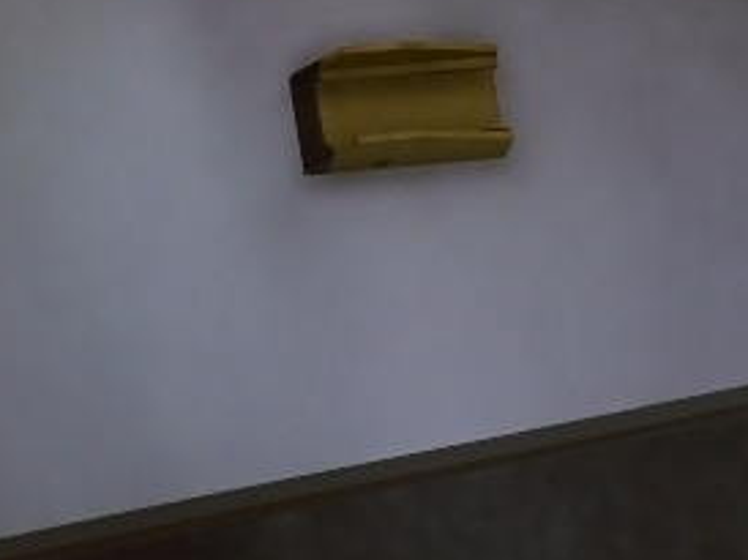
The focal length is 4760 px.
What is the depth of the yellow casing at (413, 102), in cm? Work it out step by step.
True span: about 6.3 cm
Edge pixels: (294, 114), (496, 95)
Span in the image = sqrt((496 - 294)^2 + (114 - 95)^2) = 203 px
Depth = focal length * true span / span in the image = 4760 * 6.3 / 203 = 147.7 cm
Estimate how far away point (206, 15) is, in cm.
146.9
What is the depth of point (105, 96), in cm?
145.3
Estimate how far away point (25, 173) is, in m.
1.439
